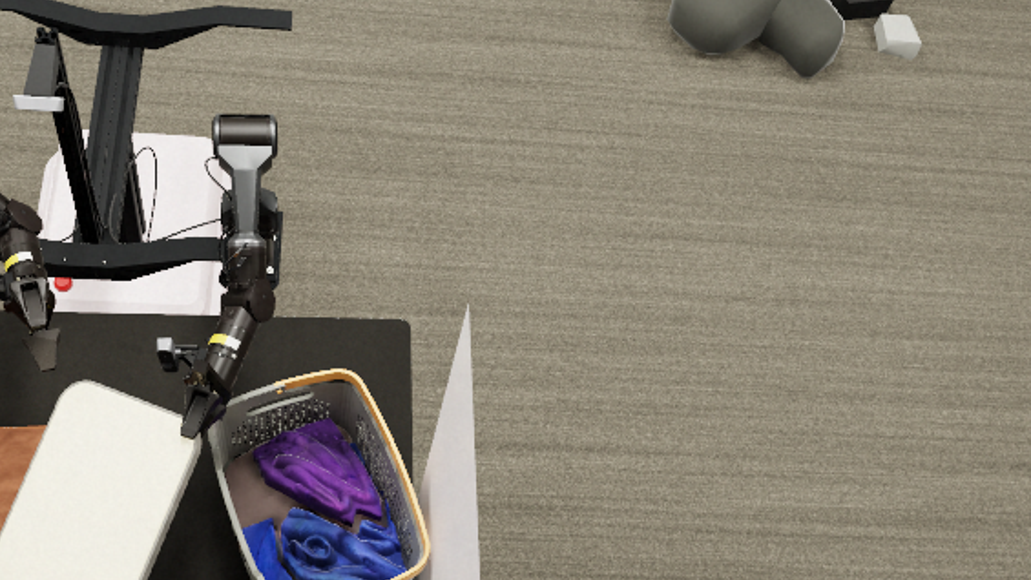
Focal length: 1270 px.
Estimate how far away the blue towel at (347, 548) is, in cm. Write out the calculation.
Physical span ≈ 18.9 cm
Edge pixels: (283, 555), (401, 544)
Span in pixels = sqrt((401 - 283)^2 + (555 - 544)^2) = 119 px
Distance from the camera = focal length * physical span / span in pixels = 1270 * 18.9 / 119 = 201.7 cm
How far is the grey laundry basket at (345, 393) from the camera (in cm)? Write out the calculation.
Physical span ≈ 27.8 cm
Edge pixels: (233, 530), (406, 472)
Span in pixels = sqrt((406 - 233)^2 + (530 - 472)^2) = 182 px
Distance from the camera = focal length * physical span / span in pixels = 1270 * 27.8 / 182 = 194.0 cm
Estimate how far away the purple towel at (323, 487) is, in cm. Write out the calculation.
Physical span ≈ 19.6 cm
Edge pixels: (285, 430), (349, 526)
Span in pixels = sqrt((349 - 285)^2 + (526 - 430)^2) = 115 px
Distance from the camera = focal length * physical span / span in pixels = 1270 * 19.6 / 115 = 216.5 cm
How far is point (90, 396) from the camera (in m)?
1.89
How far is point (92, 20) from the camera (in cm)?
260.8
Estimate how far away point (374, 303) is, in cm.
321.6
